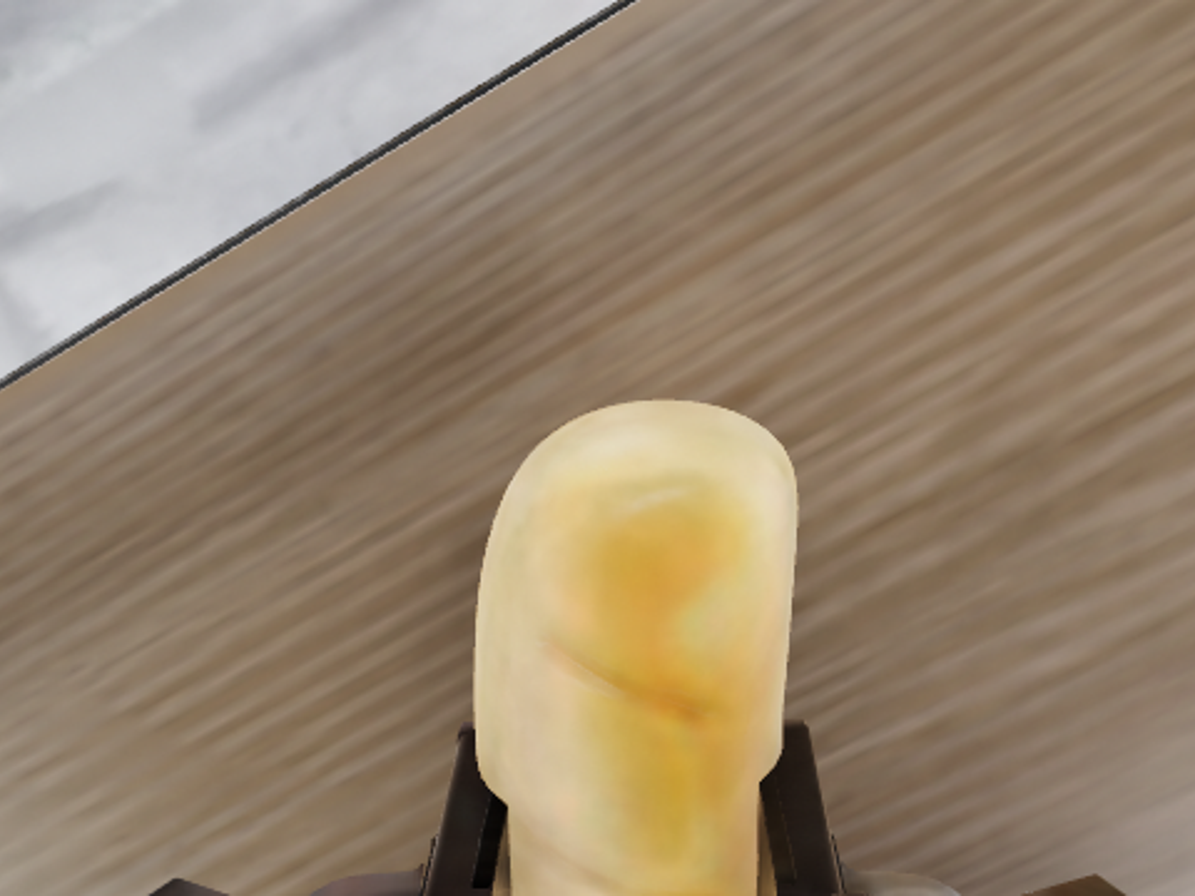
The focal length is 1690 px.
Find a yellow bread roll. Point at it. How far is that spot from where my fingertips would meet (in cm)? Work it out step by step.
Where the fingertips would meet: at (637, 797), depth ≈ 19.0 cm
Yellow bread roll: at (628, 732), depth ≈ 16.3 cm
Forward = object depth − fingertip depth = 16.3 − 19.0 = -2.7 cm
Right of the fingertips ≈ -0.1 cm
Down from the fingertips ≈ -1.2 cm
Total distance = √(forward² + right² + down²) = √((-2.7)² + (-0.1)² + (-1.2)²) = 3.0 cm
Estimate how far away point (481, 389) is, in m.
0.222
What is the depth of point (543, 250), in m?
0.216
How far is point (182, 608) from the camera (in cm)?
23.1
